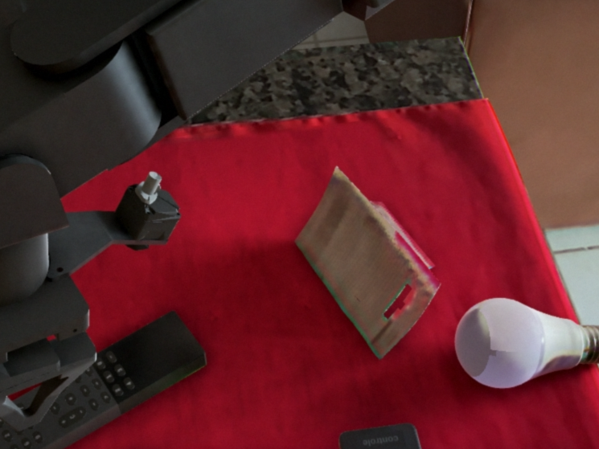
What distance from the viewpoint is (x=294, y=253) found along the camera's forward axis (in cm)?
71.2

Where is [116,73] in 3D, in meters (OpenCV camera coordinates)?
(-0.080, -0.066, 0.418)

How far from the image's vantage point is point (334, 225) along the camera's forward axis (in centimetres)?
68.9

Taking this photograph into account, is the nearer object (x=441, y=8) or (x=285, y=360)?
(x=285, y=360)

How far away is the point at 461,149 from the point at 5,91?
0.448m

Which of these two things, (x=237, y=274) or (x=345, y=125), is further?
(x=345, y=125)

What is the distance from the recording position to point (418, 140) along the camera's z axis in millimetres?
786

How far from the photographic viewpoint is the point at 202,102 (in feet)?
1.514

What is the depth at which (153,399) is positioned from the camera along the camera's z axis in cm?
63.4

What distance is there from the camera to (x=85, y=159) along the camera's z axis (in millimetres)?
438

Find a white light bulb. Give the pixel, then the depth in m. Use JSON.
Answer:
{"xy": [530, 335], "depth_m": 0.606}

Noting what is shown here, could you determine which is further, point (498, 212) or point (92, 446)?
point (498, 212)

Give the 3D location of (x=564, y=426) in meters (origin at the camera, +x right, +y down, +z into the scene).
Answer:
(0.170, 0.131, 0.624)

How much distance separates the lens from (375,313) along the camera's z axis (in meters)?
0.663

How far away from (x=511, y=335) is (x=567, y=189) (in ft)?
3.512

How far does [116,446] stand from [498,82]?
3.128 feet

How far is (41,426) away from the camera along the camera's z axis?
60.4 centimetres

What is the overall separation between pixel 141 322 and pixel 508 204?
29.2cm
